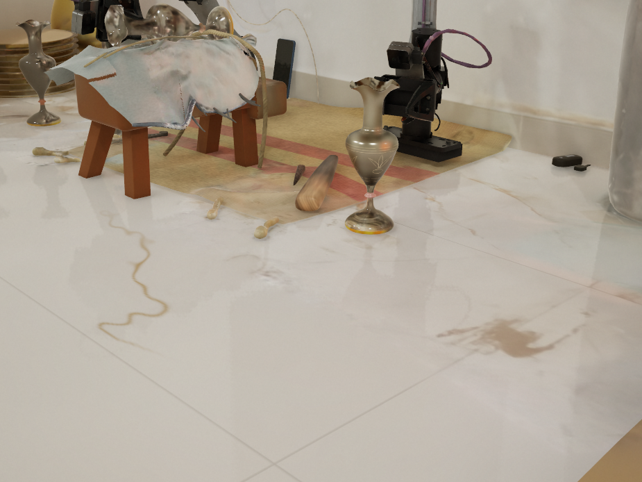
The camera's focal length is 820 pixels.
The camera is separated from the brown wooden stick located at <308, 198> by 1.4 m.
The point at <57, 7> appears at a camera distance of 2.6 m.
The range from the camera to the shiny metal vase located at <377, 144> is 1.3 m.
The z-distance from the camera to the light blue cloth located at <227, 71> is 1.6 m.
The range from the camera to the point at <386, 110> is 1.5 m.
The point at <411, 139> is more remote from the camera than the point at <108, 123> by 0.2 m.
